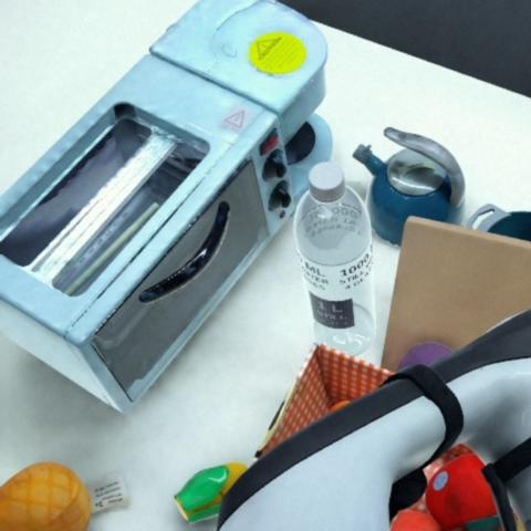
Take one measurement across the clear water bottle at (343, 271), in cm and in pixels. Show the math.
True span ~ 6.9 cm
Opposite edges: (302, 274), (372, 270)
Apparent span = sqrt((372 - 302)**2 + (274 - 270)**2) = 70 px
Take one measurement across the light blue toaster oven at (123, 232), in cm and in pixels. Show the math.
True span ~ 46.4 cm
Opposite edges: (26, 349), (305, 17)
Apparent span = sqrt((305 - 26)**2 + (349 - 17)**2) = 434 px
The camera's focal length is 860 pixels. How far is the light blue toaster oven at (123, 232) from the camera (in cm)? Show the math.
Distance from the camera = focal length * true span / apparent span = 860 * 46.4 / 434 = 91.9 cm
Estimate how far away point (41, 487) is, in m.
0.821
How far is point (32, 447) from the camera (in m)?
0.929
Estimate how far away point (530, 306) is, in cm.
88.8
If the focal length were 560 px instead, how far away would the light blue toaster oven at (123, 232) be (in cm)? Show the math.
Distance from the camera = focal length * true span / apparent span = 560 * 46.4 / 434 = 59.9 cm
